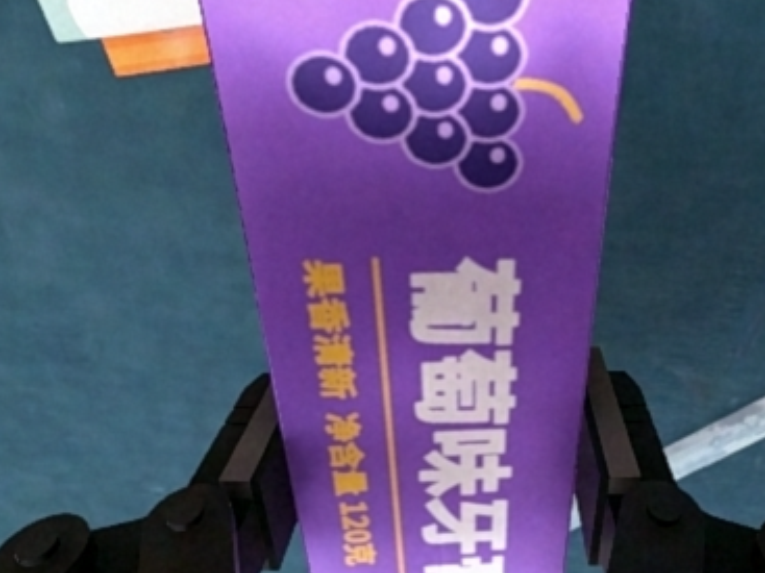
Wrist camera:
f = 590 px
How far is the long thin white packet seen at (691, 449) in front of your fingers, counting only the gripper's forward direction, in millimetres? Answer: Close to 135 mm.
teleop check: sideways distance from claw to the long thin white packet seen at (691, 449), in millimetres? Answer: My estimate is 125 mm to the right.
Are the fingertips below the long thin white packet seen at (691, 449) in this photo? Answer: No.
